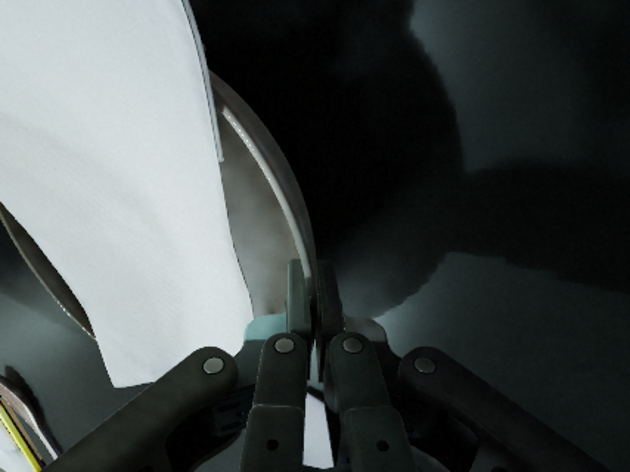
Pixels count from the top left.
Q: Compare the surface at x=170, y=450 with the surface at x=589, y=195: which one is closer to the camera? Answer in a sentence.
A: The surface at x=170, y=450 is the nearer one.
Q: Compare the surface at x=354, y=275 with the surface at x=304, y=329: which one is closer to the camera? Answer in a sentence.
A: The surface at x=304, y=329 is the nearer one.
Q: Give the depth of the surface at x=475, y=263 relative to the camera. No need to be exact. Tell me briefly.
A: Estimated at 0.18 metres.
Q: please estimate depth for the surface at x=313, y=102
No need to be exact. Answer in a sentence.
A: It's 0.17 metres away.
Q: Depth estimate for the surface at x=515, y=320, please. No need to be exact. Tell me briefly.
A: About 0.18 metres from the camera.
